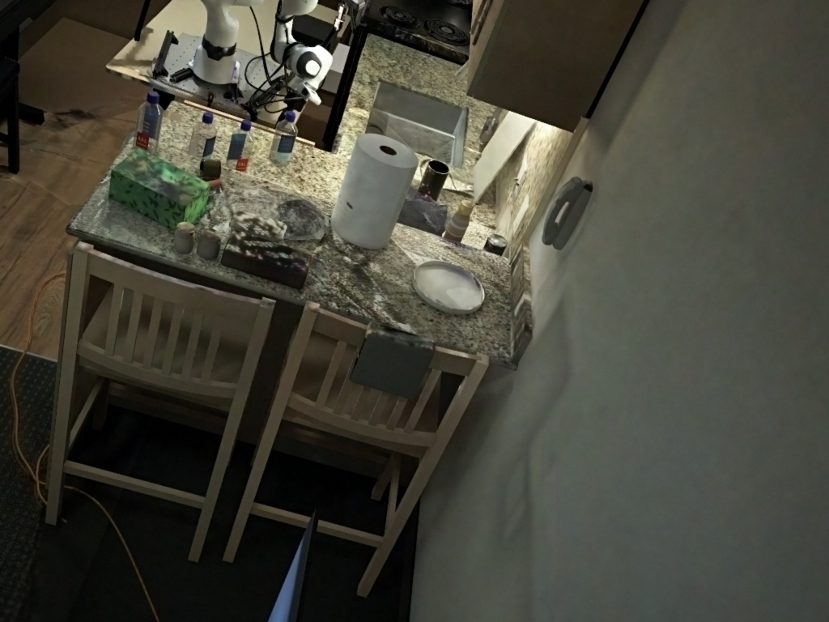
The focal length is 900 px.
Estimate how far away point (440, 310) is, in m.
2.44
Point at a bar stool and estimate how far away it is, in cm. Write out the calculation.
Pixel: (184, 338)
Endpoints: (60, 381), (238, 434)
Size in the image = √((238 - 60)² + (434 - 381)²) = 186 px
Actual size ≈ 47.1 cm
Distance = focal length × actual size / size in the image = 900 × 47.1 / 186 = 227.9 cm
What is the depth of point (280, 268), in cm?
226.8
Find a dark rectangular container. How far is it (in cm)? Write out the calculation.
Pixel: (249, 255)
Endpoints: (225, 246), (307, 273)
Size in the image = √((307 - 225)² + (273 - 246)²) = 86 px
Actual size ≈ 21.7 cm
Distance = focal length × actual size / size in the image = 900 × 21.7 / 86 = 227.1 cm
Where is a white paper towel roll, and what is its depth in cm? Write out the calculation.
Pixel: (380, 201)
Endpoints: (353, 243), (392, 138)
Size in the image = √((392 - 353)² + (243 - 138)²) = 112 px
Actual size ≈ 31.2 cm
Distance = focal length × actual size / size in the image = 900 × 31.2 / 112 = 250.7 cm
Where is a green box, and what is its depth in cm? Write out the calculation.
Pixel: (142, 185)
Endpoints: (113, 168), (203, 212)
Size in the image = √((203 - 113)² + (212 - 168)²) = 100 px
Actual size ≈ 25.1 cm
Distance = focal length × actual size / size in the image = 900 × 25.1 / 100 = 225.9 cm
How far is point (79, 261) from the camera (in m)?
2.05
